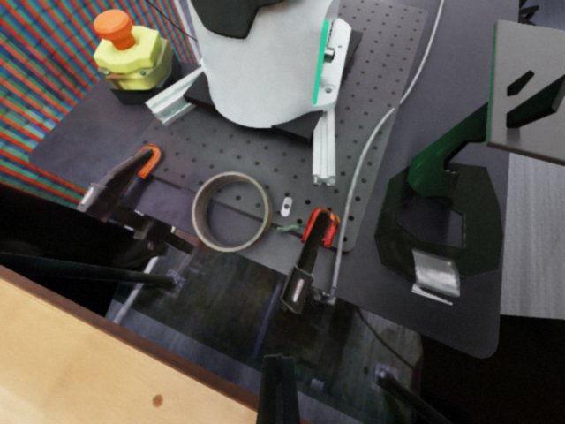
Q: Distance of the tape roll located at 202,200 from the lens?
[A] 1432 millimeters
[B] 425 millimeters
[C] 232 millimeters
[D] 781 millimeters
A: C
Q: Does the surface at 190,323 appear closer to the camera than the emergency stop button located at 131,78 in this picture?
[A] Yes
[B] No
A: B
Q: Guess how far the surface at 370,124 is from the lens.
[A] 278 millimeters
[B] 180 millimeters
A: A
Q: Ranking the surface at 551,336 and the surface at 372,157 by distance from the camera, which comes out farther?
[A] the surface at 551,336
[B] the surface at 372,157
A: A
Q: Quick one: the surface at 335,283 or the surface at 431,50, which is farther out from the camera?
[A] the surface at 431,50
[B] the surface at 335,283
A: A
